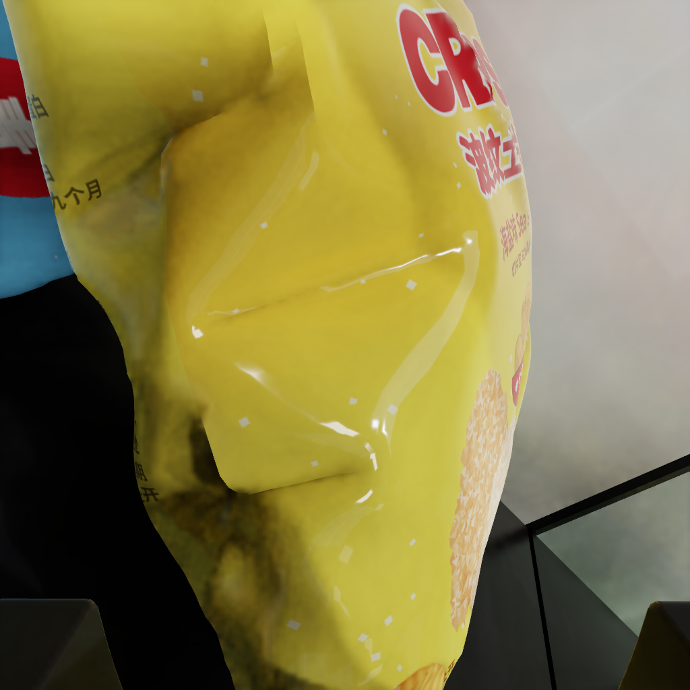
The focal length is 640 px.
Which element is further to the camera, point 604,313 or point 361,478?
point 604,313

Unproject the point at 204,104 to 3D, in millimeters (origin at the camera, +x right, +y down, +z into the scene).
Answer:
(-22, -37, 98)

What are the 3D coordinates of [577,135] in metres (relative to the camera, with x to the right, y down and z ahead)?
(0.098, -0.089, 0.270)

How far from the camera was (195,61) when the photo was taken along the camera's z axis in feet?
0.307

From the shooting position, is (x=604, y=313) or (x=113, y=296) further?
(x=604, y=313)

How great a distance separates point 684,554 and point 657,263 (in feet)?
0.708

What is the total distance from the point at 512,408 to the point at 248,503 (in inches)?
2.97

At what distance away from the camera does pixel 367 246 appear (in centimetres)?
11.1

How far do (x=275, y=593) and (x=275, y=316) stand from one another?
0.048 meters

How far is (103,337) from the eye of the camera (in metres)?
0.214

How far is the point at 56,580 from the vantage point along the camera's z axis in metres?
0.160

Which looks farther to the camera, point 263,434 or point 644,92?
point 644,92

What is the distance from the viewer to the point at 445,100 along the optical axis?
126 mm

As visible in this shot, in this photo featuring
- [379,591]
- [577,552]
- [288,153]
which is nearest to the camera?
[288,153]

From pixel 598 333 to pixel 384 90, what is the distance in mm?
252

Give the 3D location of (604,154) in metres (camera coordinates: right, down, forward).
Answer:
(0.111, -0.082, 0.273)

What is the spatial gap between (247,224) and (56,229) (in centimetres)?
9.8

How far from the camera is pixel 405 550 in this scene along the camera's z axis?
11.8cm

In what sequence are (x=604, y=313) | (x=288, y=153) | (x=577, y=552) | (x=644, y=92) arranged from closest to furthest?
(x=288, y=153) < (x=644, y=92) < (x=604, y=313) < (x=577, y=552)

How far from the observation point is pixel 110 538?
0.178 metres

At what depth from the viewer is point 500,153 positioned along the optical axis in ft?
0.495

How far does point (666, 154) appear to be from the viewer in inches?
10.65

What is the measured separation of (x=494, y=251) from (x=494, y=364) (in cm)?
2.5
